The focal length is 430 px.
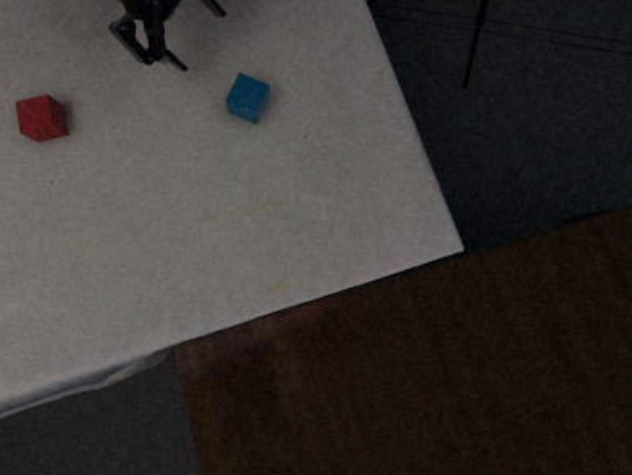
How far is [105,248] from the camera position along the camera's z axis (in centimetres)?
60.6

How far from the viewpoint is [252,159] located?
2.085 feet

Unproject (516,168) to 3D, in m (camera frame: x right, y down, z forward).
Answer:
(0.661, -0.241, 1.476)

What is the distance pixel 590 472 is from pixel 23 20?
3.579 feet

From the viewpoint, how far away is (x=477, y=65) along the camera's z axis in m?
1.488

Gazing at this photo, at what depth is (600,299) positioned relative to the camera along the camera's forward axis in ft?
2.308

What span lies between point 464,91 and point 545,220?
50.3cm

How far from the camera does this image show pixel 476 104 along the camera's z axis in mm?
1477

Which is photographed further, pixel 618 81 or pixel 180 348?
pixel 618 81

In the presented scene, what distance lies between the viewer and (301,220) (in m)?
0.638

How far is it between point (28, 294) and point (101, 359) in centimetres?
14.2

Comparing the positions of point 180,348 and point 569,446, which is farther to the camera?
point 569,446

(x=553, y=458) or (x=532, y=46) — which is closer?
(x=553, y=458)

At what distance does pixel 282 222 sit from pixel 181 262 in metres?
0.158

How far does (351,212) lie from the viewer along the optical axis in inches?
25.43

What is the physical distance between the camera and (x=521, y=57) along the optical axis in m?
1.506

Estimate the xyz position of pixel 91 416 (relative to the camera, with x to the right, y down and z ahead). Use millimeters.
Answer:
(-677, 524, 1293)
